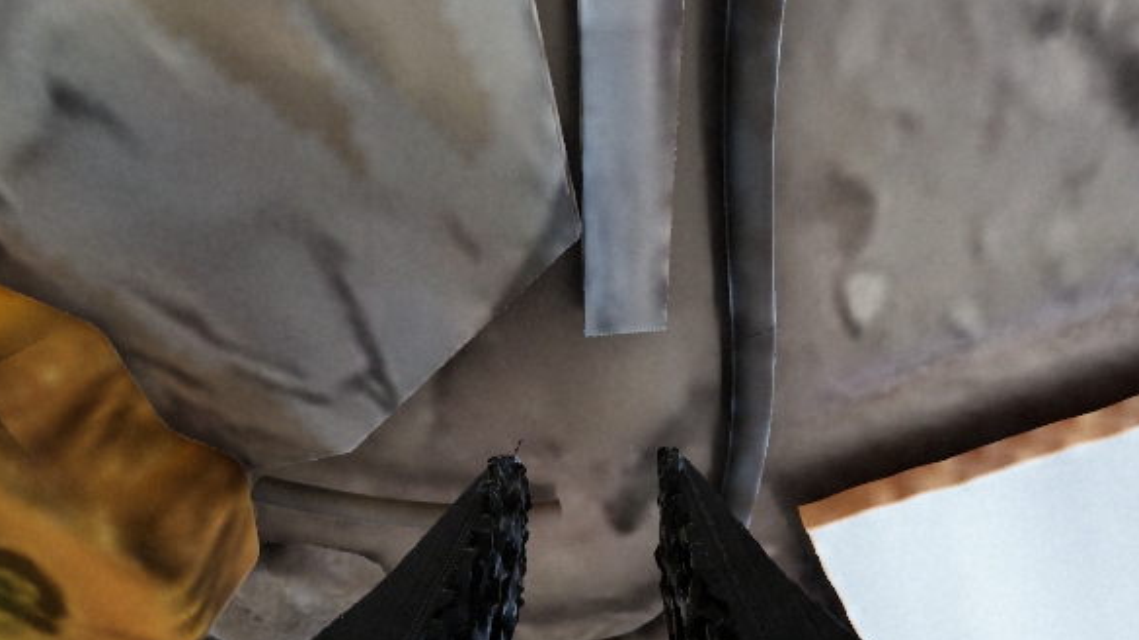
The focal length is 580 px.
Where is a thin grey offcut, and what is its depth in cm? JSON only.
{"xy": [623, 231], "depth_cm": 11.6}
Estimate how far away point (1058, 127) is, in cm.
11.5
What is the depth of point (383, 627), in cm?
5.1
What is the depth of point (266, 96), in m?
0.107
